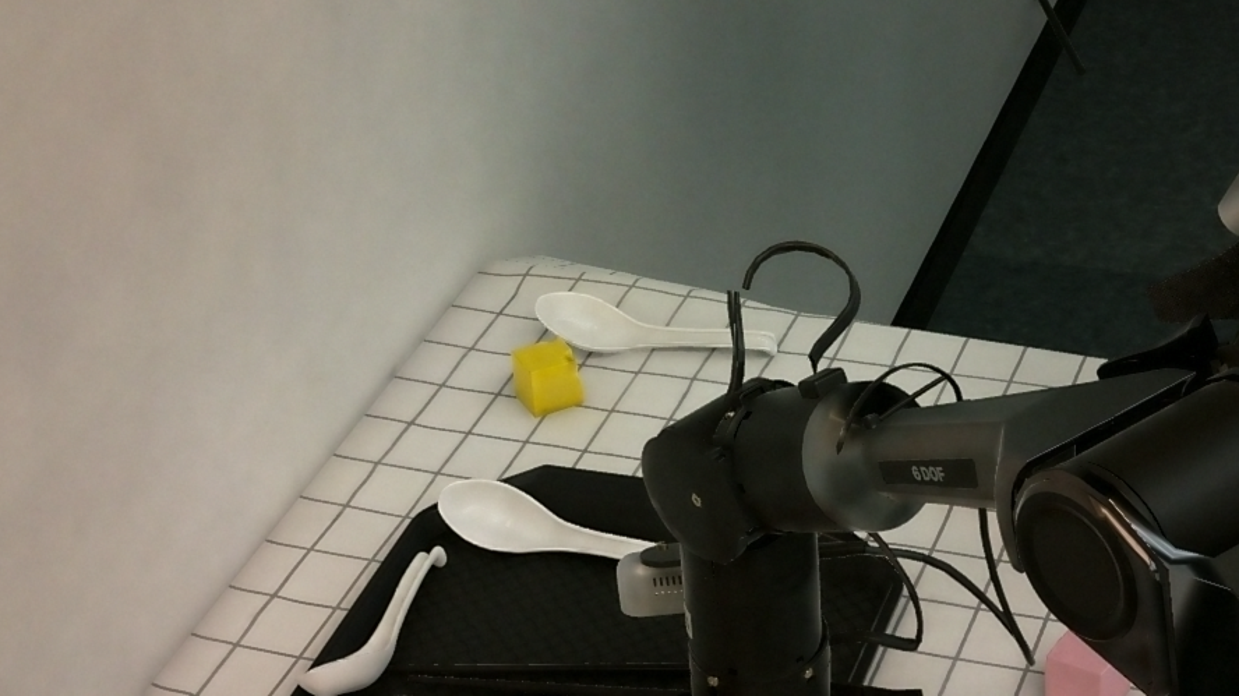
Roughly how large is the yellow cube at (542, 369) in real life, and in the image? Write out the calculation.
Physical size ≈ 4.6 cm
Edge pixels: (535, 344), (555, 411)
Size in pixels = √((555 - 535)² + (411 - 344)²) = 70 px
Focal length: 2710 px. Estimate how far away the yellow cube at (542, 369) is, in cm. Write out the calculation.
Depth = focal length × physical size / size in pixels = 2710 × 4.6 / 70 = 178.1 cm
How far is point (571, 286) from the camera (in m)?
1.877
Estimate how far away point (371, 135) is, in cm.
171.6
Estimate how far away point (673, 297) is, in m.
1.858
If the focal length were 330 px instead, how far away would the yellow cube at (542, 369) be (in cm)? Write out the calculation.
Depth = focal length × physical size / size in pixels = 330 × 4.6 / 70 = 21.7 cm
